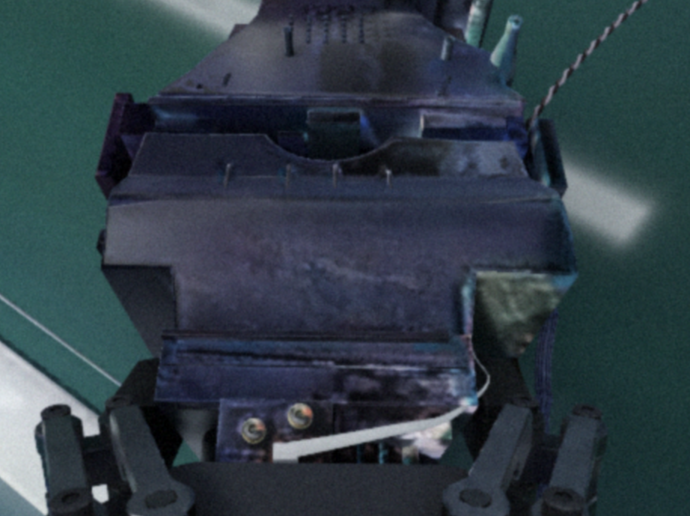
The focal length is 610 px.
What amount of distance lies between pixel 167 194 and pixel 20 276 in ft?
0.61

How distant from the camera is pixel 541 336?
0.696 feet

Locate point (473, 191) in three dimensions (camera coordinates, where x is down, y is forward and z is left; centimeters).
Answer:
(-1.8, 17.1, -3.6)

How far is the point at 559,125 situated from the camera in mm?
360

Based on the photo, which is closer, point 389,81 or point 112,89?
point 389,81

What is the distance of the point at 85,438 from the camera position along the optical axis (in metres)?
0.14

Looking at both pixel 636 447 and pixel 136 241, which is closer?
pixel 136 241

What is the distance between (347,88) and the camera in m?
0.20

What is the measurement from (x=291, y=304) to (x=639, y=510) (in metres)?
0.20

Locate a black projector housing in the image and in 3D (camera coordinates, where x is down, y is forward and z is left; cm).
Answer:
(339, 229), at (-0.8, 16.7, 0.2)

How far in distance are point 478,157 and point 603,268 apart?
16.7cm

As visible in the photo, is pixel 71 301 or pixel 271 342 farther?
pixel 71 301

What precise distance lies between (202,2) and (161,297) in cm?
28.3

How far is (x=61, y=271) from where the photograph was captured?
31.1 cm

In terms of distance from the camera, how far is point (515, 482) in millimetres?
140

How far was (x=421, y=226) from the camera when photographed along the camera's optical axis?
6.60 inches

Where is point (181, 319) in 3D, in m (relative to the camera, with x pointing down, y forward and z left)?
(0.017, 0.163, 0.044)

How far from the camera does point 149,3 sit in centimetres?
39.7
